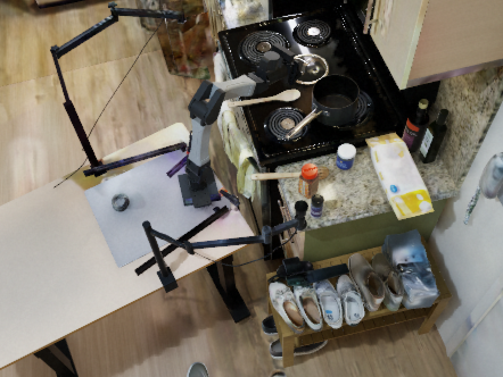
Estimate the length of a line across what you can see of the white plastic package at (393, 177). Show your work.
Physical size ≈ 14.2 cm
Endpoints: (381, 183), (416, 167)
Size in pixels = √((416 - 381)² + (183 - 167)²) = 38 px
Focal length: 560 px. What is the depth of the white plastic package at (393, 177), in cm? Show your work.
Depth = focal length · physical size / size in pixels = 560 · 14.2 / 38 = 209.3 cm
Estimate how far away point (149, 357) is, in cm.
271.3
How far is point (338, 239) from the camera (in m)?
2.287
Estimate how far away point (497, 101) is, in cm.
167.3
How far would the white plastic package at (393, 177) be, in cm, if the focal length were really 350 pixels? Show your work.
Depth = focal length · physical size / size in pixels = 350 · 14.2 / 38 = 130.8 cm
